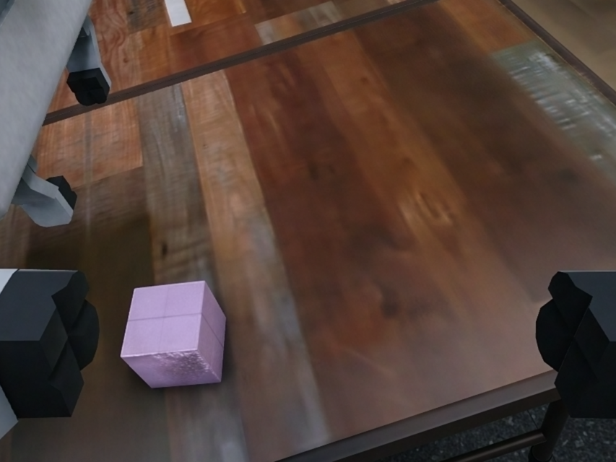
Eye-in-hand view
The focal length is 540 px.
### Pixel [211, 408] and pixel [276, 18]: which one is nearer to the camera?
pixel [211, 408]

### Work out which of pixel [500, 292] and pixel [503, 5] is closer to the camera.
pixel [500, 292]

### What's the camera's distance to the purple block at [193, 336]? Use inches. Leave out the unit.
12.8

